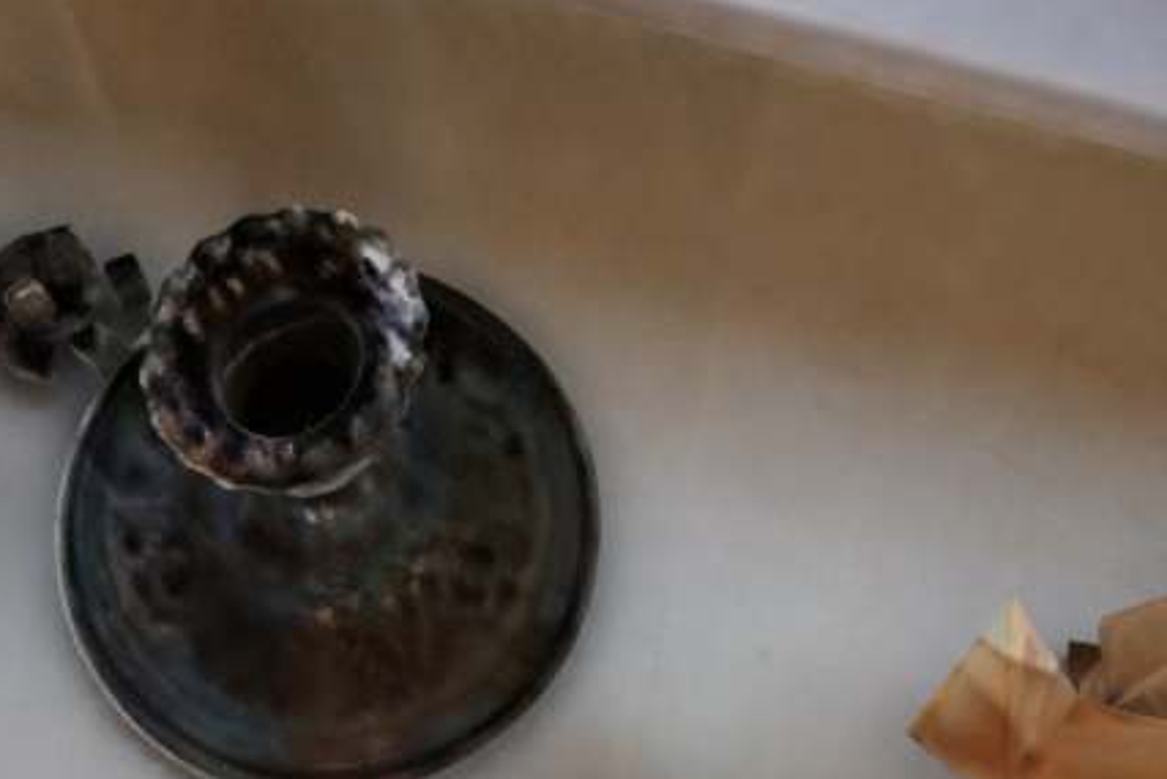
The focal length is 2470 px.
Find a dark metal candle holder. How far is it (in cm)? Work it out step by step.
Location: (280, 531)
Endpoints: (161, 748), (485, 309)
Apparent span = sqrt((485 - 161)^2 + (748 - 309)^2) = 546 px
True span: about 9.6 cm
Depth = focal length * true span / apparent span = 2470 * 9.6 / 546 = 43.4 cm
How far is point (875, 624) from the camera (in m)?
0.42
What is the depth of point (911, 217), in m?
0.45
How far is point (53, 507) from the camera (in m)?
0.43
